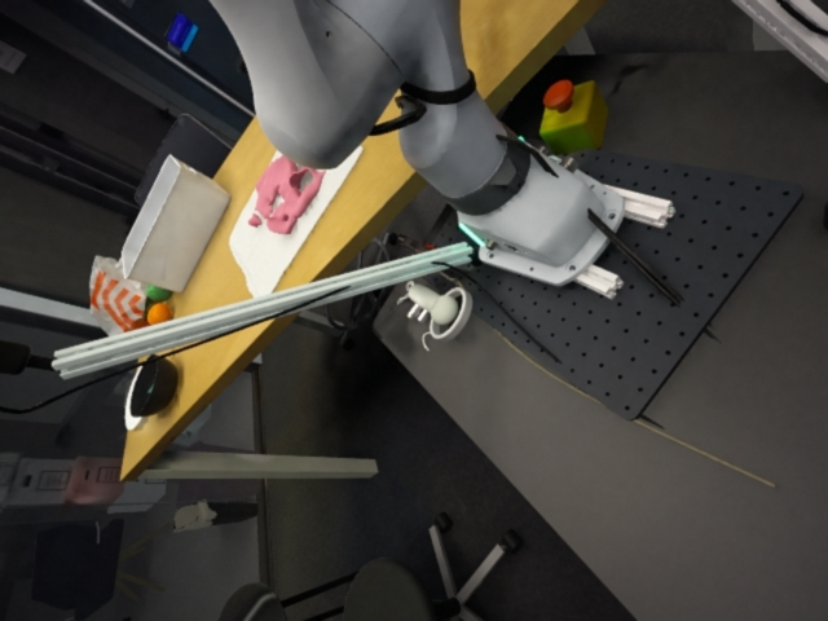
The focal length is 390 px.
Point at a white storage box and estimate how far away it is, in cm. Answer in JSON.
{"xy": [168, 261], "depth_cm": 121.0}
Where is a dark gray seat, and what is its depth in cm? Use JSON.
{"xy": [375, 584], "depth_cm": 109.1}
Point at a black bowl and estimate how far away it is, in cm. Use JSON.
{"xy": [161, 401], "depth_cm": 101.0}
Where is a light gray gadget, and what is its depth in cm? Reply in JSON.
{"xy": [432, 302], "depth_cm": 65.7}
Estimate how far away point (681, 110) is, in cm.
52.6
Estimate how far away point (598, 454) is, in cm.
46.2
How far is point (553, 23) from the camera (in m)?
0.539
